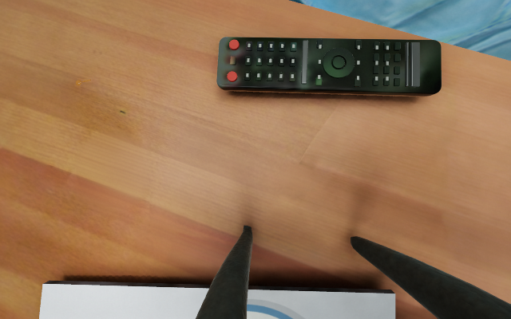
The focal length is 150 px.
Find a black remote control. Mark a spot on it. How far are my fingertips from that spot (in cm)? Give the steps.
Where the fingertips would meet: at (300, 242), depth: about 12.7 cm
Black remote control: at (372, 77), depth: about 11.9 cm
Forward = object depth - fingertip depth = 11.9 - 12.7 = -0.8 cm
Right of the fingertips: about 5.3 cm
Down from the fingertips: about -13.2 cm
Total distance = sqrt(forward^2 + right^2 + down^2) = sqrt((-0.8)^2 + 5.3^2 + (-13.2)^2) = 14.2 cm
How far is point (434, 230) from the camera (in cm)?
12.8
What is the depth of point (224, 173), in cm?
13.8
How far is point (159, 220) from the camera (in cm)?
13.8
